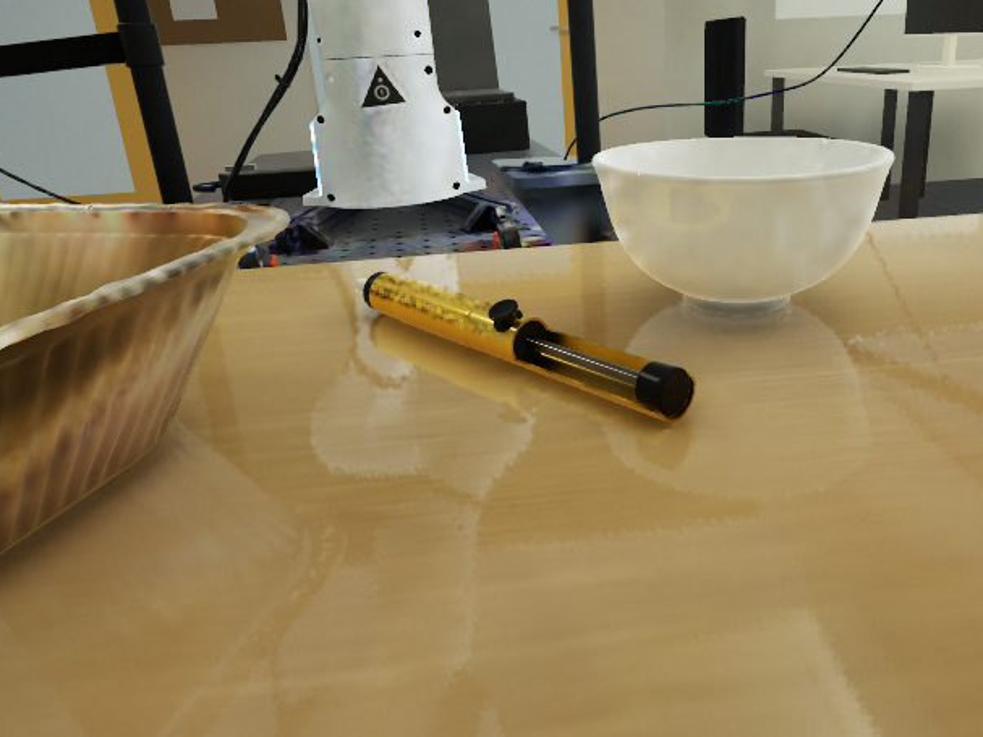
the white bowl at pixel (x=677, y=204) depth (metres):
0.279
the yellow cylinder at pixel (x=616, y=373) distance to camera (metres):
0.246
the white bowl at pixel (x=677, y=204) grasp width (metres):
0.102
